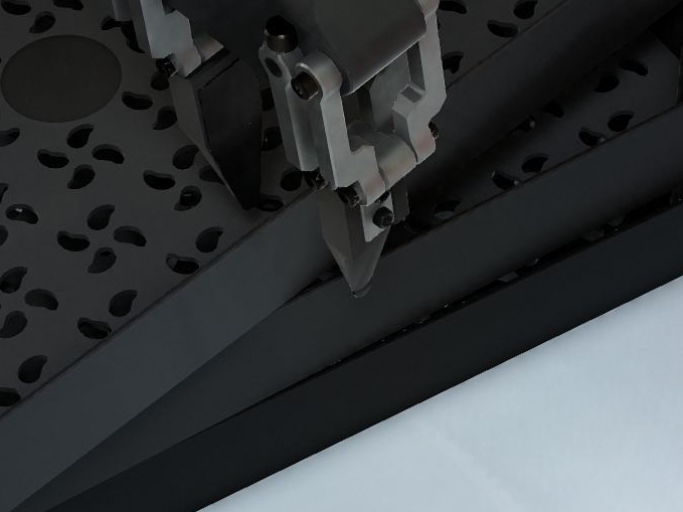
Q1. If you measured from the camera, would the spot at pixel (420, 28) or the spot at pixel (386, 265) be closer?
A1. The spot at pixel (420, 28)

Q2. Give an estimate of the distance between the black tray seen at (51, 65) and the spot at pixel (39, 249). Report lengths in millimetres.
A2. 70 millimeters

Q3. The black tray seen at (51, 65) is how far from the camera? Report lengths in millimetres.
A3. 772 millimeters

